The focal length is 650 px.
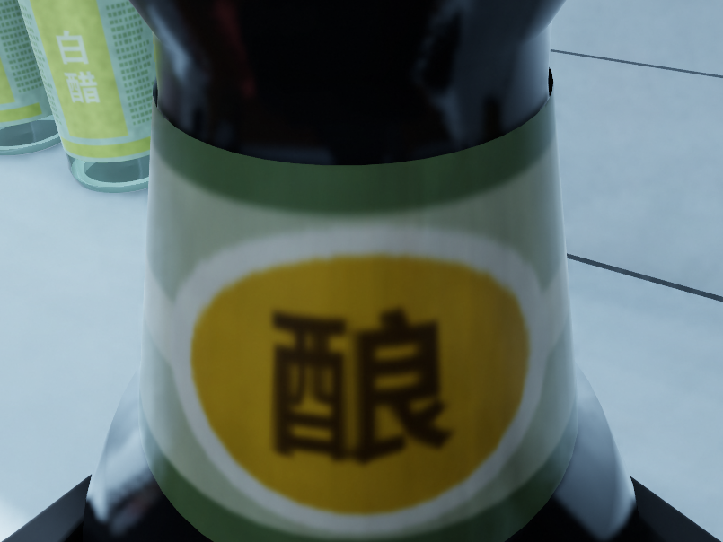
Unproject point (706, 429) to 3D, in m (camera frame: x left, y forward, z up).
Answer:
(-0.116, 0.226, -0.053)

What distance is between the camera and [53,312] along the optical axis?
0.911 ft

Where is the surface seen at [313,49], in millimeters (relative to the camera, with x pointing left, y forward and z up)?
(3, 35, 12)

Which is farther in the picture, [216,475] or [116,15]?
[116,15]

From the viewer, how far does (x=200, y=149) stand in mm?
43

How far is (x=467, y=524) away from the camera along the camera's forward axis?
0.06 meters

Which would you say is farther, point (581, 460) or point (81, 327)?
point (81, 327)

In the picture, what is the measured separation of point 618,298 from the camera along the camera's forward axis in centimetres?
28.3

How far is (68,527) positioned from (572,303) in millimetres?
238

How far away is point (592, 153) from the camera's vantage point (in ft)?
0.90

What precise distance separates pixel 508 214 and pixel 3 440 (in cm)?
23.2

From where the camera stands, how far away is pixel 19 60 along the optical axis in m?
0.37

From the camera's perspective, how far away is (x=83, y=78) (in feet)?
1.03

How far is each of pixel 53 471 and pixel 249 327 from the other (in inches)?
7.92

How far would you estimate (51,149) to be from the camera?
1.333ft

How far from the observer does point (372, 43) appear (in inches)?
1.37

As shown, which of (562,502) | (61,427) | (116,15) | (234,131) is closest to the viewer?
(234,131)

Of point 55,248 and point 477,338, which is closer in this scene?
point 477,338

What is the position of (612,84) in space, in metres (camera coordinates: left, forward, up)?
(-0.097, 0.256, 0.072)

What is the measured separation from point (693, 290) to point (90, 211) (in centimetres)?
29.6

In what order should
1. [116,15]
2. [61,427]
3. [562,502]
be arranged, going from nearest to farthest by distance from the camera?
[562,502] → [61,427] → [116,15]

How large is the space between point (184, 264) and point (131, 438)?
3.0 cm
